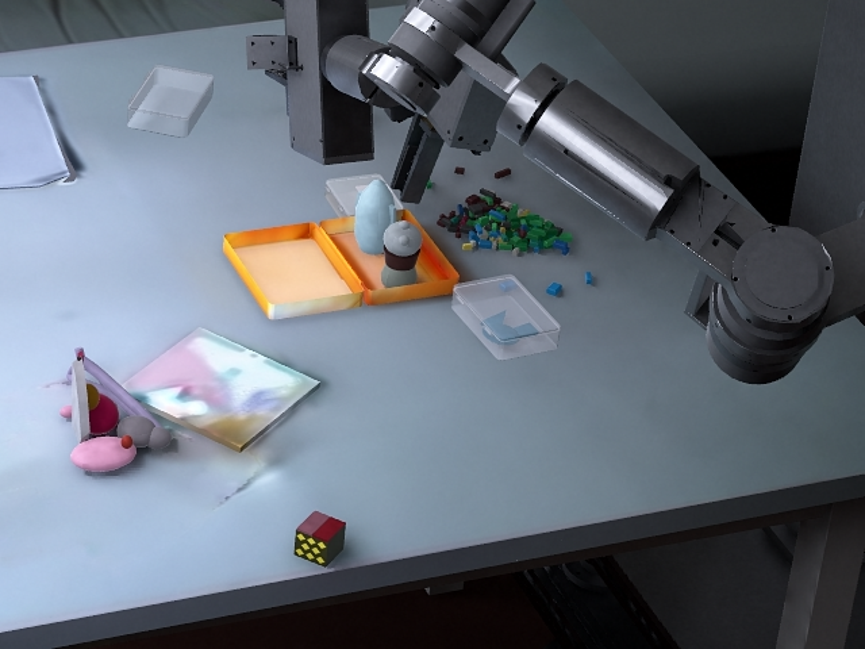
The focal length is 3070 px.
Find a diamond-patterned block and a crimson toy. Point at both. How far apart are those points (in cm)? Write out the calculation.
Diamond-patterned block: at (310, 540), depth ≈ 244.7 cm
Crimson toy: at (97, 406), depth ≈ 256.9 cm
Gap in the image plane ≈ 21.0 cm
Depth gap = 256.9 - 244.7 = 12.2 cm
Total distance = sqrt(gap in the image plane^2 + depth gap^2) = sqrt(21.0^2 + 12.2^2) = 24.3 cm
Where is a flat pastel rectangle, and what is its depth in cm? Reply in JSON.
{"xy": [212, 387], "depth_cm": 264.4}
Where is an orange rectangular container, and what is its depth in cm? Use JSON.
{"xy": [302, 256], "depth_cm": 284.8}
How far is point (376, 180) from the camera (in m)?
2.833
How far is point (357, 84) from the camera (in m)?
2.344
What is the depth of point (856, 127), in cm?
287.5
